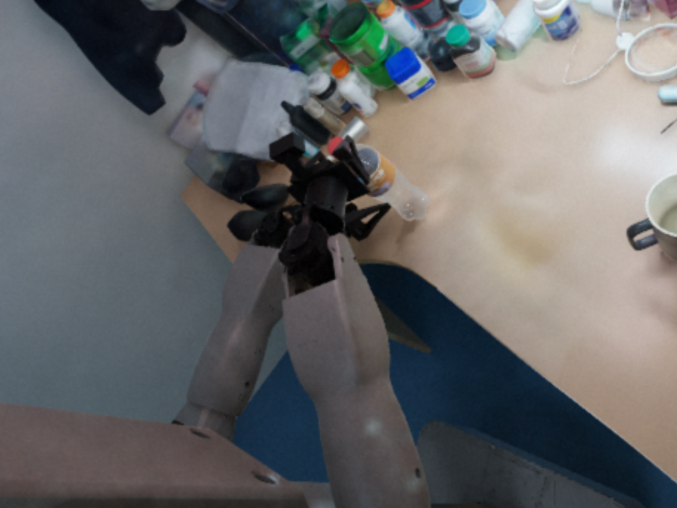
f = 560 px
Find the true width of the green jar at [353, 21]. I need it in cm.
~12.6 centimeters.
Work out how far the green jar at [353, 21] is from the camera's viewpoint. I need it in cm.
~108.9 centimeters.
